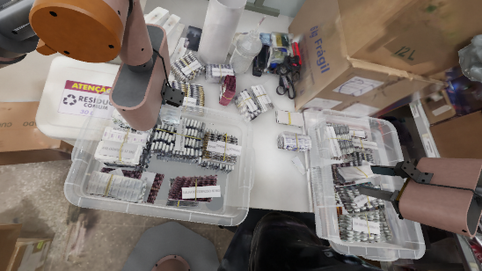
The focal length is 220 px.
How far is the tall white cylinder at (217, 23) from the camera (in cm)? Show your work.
True span ≈ 8.8 cm
Endpoints: (205, 20), (236, 28)
Span in pixels = sqrt((236 - 205)^2 + (28 - 20)^2) = 32 px
Distance = focal length * true span / span in pixels = 220 * 8.8 / 32 = 60.5 cm
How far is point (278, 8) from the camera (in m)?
0.87
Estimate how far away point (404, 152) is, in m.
0.90
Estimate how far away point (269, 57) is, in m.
0.70
